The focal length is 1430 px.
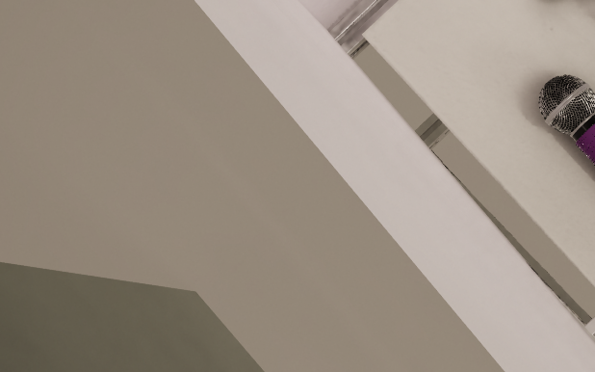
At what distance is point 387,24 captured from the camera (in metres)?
1.363

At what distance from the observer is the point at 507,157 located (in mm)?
1320

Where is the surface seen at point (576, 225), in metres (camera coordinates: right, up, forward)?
(0.254, -0.036, 1.298)

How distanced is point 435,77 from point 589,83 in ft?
0.471

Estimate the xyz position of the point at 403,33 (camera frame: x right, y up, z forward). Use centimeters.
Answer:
(10.1, 14.5, 135.8)

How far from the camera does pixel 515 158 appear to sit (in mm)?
1318

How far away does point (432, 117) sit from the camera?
1.964 m

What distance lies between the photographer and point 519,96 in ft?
4.344

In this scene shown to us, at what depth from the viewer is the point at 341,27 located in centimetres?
139.5

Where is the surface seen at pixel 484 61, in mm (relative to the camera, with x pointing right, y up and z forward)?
(175, 117, 1336)

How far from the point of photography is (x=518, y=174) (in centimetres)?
131.6

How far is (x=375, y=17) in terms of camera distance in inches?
54.62

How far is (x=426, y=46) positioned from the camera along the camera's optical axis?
1351 mm

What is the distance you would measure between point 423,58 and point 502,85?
3.13 inches

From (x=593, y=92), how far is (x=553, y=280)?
65.8cm

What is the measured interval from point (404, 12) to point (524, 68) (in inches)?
5.01

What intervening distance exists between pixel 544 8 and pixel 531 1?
13mm

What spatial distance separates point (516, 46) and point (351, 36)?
16.4cm
